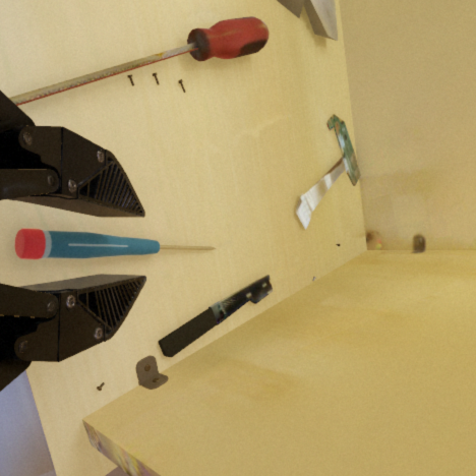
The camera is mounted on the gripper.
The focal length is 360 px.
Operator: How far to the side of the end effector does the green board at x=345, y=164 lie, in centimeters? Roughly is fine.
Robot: 16 centimeters to the right
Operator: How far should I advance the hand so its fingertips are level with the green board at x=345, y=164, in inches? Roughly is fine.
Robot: around 11 inches
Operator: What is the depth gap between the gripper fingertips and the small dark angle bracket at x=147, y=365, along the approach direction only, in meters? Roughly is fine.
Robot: around 0.04 meters
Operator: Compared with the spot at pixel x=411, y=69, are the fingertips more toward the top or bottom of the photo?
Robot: bottom
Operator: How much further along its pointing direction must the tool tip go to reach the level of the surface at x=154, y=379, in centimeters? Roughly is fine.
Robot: around 4 centimeters
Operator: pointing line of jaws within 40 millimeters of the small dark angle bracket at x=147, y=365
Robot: no
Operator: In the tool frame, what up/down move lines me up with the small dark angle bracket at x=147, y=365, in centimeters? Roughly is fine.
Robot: 8 centimeters down
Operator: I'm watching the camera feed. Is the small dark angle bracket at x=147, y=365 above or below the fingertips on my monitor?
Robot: below
